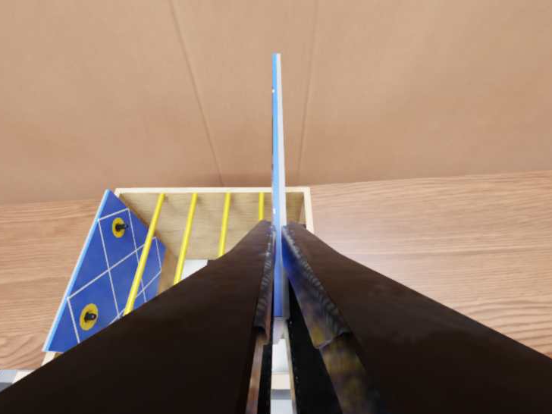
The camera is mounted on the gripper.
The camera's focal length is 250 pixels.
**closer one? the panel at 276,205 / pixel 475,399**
Pixel 475,399 is nearer.

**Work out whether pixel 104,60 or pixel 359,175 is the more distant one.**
Pixel 359,175 is further.

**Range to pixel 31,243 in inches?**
The depth is 17.8in.

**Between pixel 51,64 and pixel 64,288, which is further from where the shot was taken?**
Pixel 64,288 is deeper.

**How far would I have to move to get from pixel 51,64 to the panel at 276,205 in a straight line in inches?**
The distance is about 14.8in.

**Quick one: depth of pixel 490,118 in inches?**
Around 16.4in.

